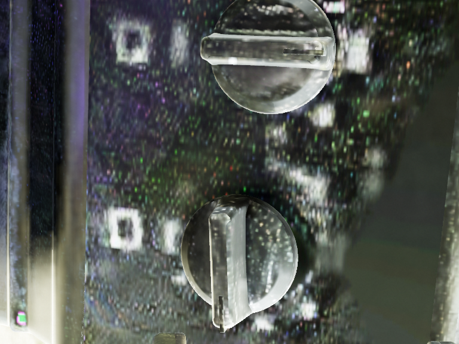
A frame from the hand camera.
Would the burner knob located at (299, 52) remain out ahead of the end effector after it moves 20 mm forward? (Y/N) Y.
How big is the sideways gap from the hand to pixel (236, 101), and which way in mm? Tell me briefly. Roughly 12 mm left.
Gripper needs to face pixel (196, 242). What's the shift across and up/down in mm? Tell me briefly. 26 mm left and 12 mm up, roughly.
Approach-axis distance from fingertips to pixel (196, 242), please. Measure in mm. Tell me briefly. Approximately 74 mm.
